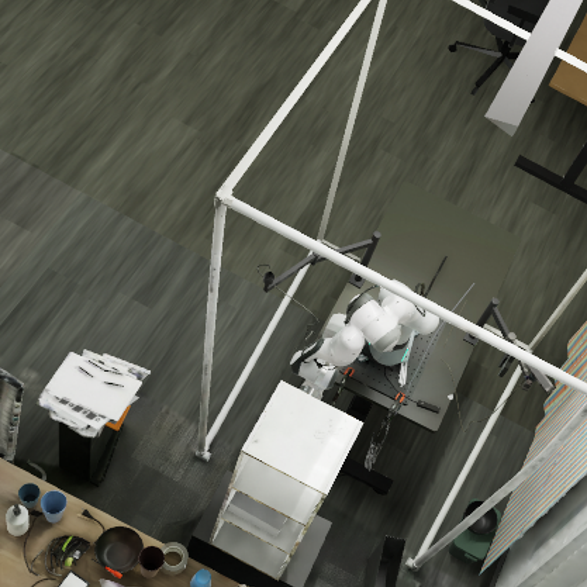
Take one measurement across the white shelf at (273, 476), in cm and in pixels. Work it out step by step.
Physical span ≈ 31.0 cm
Opposite edges: (238, 457), (322, 502)
Span in pixels = √((322 - 238)² + (502 - 457)²) = 95 px
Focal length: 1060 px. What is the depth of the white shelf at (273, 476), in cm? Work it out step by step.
Depth = focal length × physical span / span in pixels = 1060 × 31.0 / 95 = 345.9 cm
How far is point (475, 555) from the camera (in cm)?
475.9
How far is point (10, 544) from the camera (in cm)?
373.7
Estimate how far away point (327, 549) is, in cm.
476.0
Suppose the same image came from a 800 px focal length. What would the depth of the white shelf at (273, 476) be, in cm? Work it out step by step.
Depth = focal length × physical span / span in pixels = 800 × 31.0 / 95 = 261.1 cm
